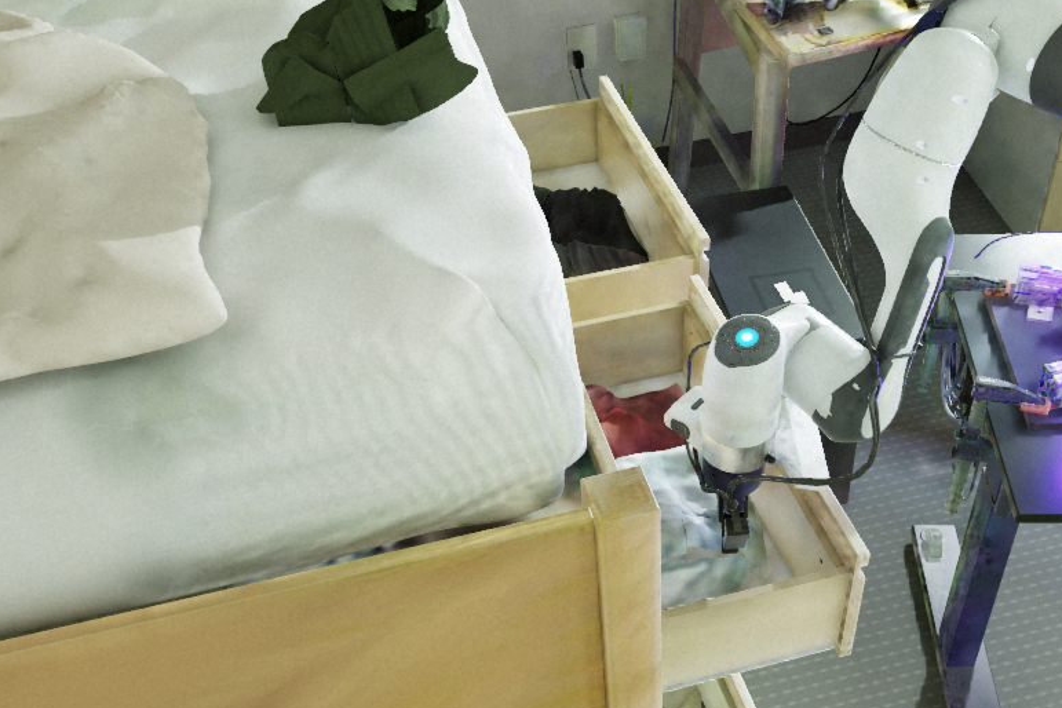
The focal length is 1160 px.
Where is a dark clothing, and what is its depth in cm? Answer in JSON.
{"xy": [393, 73], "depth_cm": 125.9}
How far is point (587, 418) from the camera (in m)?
1.290
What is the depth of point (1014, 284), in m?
1.727
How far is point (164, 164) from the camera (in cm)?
119.3
